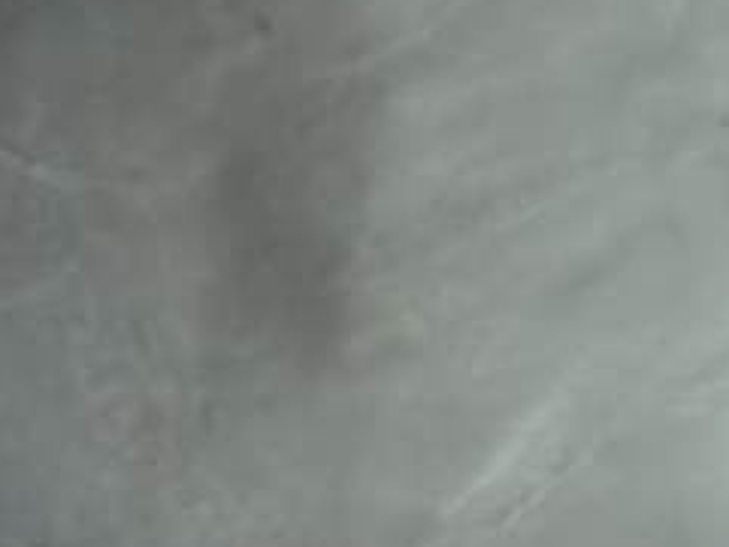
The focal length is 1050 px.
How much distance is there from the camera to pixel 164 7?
13.3cm

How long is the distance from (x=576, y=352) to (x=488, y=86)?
0.042 meters

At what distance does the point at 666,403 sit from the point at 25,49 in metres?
0.100

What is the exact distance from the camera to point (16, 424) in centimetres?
16.9

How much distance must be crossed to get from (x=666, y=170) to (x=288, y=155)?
0.164ft

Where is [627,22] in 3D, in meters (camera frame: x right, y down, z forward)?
(0.032, -0.031, 0.125)

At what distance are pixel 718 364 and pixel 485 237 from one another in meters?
0.039

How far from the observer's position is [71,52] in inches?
5.41

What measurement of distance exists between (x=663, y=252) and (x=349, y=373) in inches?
1.92

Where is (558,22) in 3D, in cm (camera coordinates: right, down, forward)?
(2.4, -3.1, 12.6)

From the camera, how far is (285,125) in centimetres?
13.8

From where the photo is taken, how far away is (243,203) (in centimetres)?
14.5

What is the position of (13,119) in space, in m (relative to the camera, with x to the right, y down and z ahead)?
(-0.046, -0.021, 0.143)

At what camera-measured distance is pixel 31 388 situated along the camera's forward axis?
0.542ft

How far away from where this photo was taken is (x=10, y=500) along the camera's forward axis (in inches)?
6.97

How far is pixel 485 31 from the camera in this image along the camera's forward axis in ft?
0.420

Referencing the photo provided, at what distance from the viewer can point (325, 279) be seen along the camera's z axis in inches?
5.86
